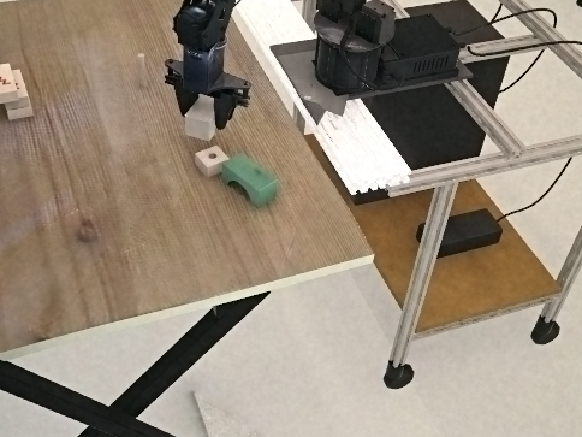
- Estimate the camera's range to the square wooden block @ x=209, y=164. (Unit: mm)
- 920 mm
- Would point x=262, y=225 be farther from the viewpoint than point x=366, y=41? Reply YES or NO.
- NO
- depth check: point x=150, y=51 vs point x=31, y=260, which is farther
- Point x=150, y=51
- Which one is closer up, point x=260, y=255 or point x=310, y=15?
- Point x=260, y=255
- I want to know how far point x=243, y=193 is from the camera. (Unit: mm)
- 915 mm
